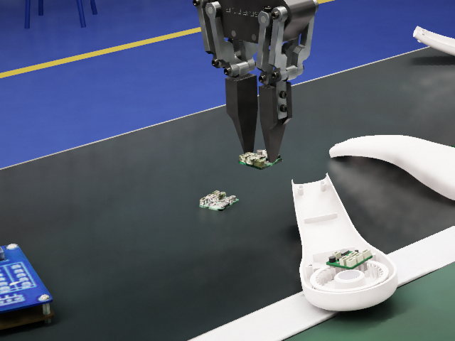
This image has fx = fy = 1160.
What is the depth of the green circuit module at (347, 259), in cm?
77.3
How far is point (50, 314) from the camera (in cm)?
75.8
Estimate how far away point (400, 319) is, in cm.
74.7
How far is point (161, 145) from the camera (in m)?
1.085
